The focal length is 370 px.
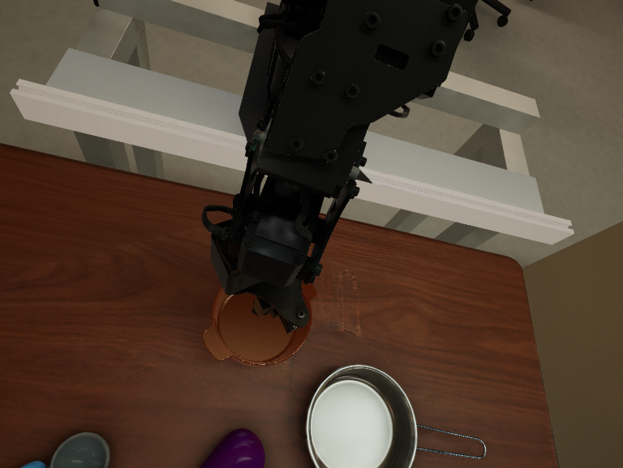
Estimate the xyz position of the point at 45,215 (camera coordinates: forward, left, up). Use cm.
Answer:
(33.9, 24.5, 1.7)

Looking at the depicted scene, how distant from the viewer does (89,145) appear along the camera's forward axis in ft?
1.608

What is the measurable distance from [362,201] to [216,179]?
0.511 metres

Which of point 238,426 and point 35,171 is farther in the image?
point 35,171

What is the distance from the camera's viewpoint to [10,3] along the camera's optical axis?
1285mm

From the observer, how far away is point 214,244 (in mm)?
202

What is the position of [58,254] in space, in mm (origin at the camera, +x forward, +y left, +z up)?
(327, 224, -18)

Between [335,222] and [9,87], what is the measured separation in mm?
1439

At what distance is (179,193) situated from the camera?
1.263 ft

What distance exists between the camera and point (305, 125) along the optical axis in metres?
0.131

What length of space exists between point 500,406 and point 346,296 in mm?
193

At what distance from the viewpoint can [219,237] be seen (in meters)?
0.197

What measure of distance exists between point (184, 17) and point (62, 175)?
257 mm

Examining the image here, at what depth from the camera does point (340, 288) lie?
38.8 cm

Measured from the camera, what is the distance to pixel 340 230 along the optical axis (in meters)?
0.419

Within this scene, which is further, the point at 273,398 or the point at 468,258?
the point at 468,258

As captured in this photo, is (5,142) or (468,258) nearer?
(468,258)
